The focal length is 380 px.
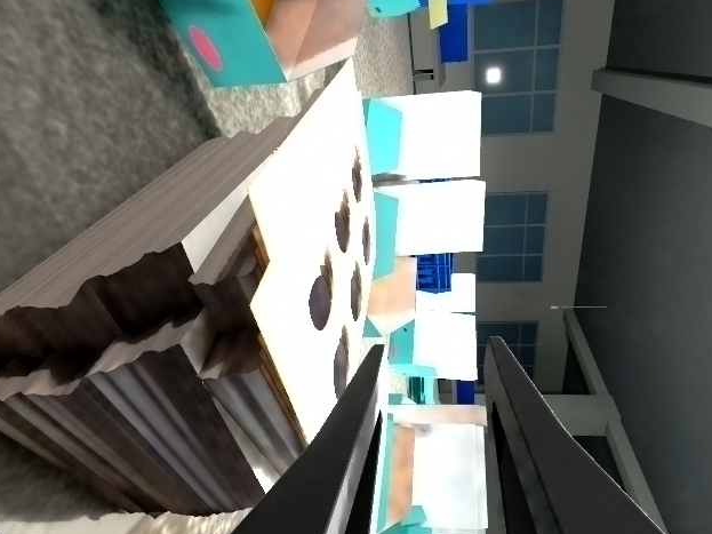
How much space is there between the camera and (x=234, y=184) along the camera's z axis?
17.7 centimetres

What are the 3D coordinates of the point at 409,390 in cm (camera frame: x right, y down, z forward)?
(19.6, 39.9, 122.7)

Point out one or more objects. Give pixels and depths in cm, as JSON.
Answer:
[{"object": "teal box", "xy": [450, 341], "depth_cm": 108.0}, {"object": "white holed insert", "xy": [279, 210], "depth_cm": 13.4}]

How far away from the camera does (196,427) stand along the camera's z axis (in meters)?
0.168

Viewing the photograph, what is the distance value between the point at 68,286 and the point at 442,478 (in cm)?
79.5

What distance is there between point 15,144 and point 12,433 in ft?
0.415

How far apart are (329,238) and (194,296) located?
0.068m

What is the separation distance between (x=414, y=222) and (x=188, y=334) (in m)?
0.469

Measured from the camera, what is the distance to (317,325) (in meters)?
0.225

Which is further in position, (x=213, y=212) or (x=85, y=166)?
(x=85, y=166)

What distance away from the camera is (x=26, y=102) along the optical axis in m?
0.210

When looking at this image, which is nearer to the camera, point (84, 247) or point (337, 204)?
point (84, 247)

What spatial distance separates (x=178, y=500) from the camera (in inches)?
8.73

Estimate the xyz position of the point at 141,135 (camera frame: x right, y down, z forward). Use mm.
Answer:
(-126, -83, 268)

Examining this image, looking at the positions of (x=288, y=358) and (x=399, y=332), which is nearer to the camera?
(x=288, y=358)

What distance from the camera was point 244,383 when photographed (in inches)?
5.58

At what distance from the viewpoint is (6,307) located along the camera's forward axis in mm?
180

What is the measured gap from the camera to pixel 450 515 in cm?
72.7
